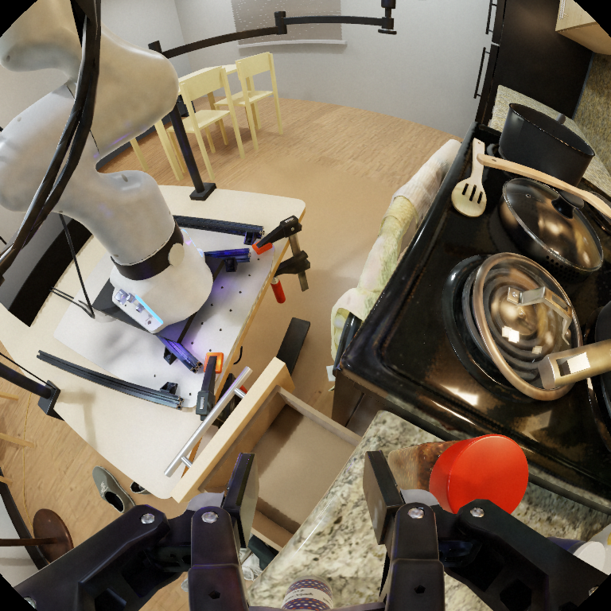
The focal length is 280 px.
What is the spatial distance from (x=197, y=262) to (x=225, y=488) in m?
0.36

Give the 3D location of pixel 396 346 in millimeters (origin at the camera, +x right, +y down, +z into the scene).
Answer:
(86, 39, 253)

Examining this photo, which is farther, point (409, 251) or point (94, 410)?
point (94, 410)

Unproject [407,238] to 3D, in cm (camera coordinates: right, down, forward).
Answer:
(28.9, -19.0, 74.0)

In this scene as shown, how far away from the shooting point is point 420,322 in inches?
10.37

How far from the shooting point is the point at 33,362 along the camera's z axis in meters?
0.44

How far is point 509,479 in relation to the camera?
102 millimetres

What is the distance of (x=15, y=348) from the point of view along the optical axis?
1.500ft

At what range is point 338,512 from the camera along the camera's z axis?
8.67 inches

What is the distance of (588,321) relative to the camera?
0.776 feet

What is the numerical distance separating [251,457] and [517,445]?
142 mm

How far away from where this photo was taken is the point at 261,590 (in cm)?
17.5

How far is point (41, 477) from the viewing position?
2.842 feet

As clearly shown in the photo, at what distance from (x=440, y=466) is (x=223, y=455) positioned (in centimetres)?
27.9

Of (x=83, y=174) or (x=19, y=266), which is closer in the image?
(x=83, y=174)

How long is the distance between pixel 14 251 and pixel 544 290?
367 millimetres

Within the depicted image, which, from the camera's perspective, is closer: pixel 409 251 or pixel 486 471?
pixel 486 471
